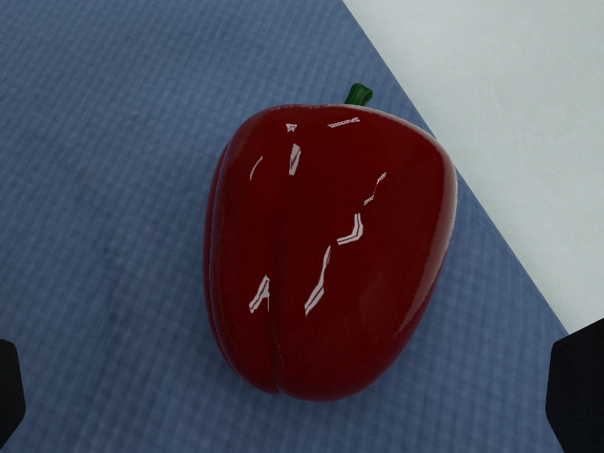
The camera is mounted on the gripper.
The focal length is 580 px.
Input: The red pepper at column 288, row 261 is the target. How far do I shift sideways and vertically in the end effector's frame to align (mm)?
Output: Shift 5 millimeters to the left and 17 millimeters down.
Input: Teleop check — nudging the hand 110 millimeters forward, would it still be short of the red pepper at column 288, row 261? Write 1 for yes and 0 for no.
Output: 0
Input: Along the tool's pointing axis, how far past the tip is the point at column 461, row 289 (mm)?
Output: Close to 123 millimeters.
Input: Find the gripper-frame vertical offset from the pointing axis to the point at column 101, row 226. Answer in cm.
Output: The TCP, moving up or down in the gripper's frame to center on the point at column 101, row 226, needs to go 3.7 centimeters down.
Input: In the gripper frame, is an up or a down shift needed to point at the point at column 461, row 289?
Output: For pointing at the point at column 461, row 289, the required vertical shift in the end effector's frame is down.
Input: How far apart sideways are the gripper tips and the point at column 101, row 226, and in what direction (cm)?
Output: Maybe 8.6 centimeters to the left.
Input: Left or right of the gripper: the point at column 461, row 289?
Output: Right for the point at column 461, row 289.
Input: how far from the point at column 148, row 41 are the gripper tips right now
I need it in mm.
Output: It's 238 millimeters.
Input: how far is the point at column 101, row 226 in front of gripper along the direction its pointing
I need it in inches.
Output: About 5.8 inches along the axis.
